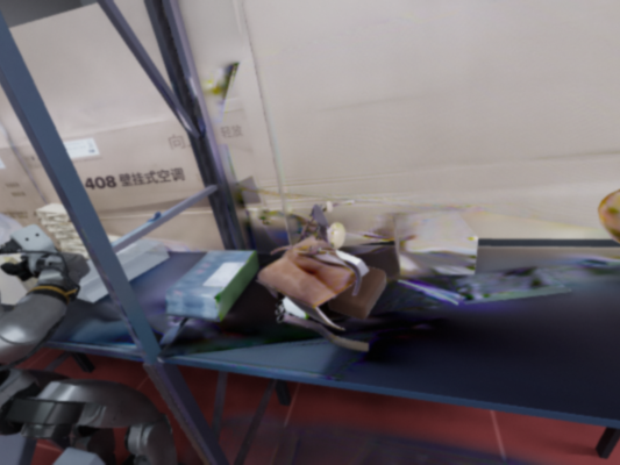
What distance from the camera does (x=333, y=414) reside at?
3.974 feet

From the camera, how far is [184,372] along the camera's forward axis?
1535mm

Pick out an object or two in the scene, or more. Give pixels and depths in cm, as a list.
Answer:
- brown handbag (326, 279): 58.2 cm
- blue-grey box (211, 298): 66.0 cm

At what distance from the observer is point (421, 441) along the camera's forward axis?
1.07m

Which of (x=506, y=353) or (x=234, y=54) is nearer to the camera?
(x=506, y=353)

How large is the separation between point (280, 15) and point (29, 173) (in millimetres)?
1028

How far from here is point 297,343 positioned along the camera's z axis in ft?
1.93

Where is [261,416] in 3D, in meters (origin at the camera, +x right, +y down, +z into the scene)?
(-0.174, 0.671, 1.076)

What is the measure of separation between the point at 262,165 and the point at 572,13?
2.398ft

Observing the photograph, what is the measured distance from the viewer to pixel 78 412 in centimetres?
69.2

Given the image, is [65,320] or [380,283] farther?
[65,320]

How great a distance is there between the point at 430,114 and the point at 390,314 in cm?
48.9

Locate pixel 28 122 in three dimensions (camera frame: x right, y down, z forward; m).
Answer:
(-0.390, -0.153, 0.429)

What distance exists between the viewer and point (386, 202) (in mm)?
825

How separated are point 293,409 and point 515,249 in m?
1.07

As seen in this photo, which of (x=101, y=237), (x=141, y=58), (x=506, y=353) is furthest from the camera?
(x=141, y=58)

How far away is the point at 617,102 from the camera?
59.1cm

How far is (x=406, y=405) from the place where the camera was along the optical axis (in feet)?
3.90
